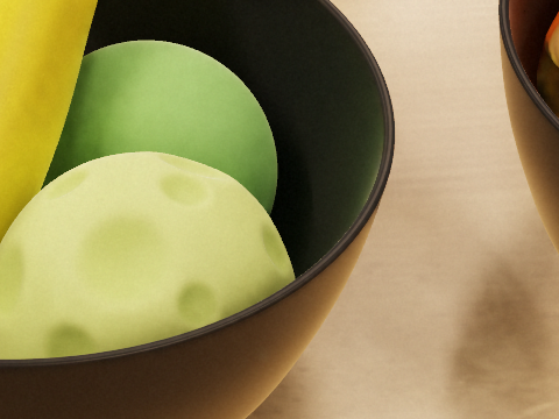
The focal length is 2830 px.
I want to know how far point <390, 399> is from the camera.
about 644 mm
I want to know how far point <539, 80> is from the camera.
about 680 mm
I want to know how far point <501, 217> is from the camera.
about 699 mm
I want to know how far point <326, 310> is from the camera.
about 597 mm
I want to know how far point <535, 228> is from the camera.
about 697 mm
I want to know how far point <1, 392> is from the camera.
about 551 mm
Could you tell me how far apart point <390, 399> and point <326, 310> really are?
about 54 mm
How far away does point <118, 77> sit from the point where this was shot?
about 627 mm
